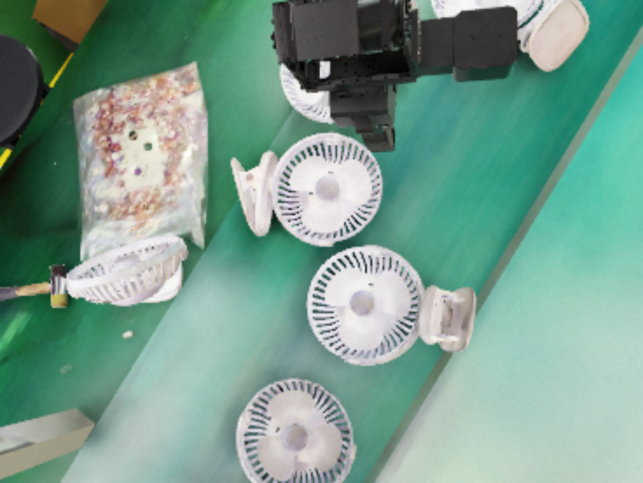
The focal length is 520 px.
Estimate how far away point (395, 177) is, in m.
0.74
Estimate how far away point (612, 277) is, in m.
0.67
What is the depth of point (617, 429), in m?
0.64
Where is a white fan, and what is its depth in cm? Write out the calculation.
Pixel: (364, 305)
Edge pixels: (391, 250), (391, 360)
Size in pixels = 360 - 250 = 110 px
Actual size ≈ 13.9 cm
Depth = focal length × actual size / size in pixels = 520 × 13.9 / 110 = 65.7 cm
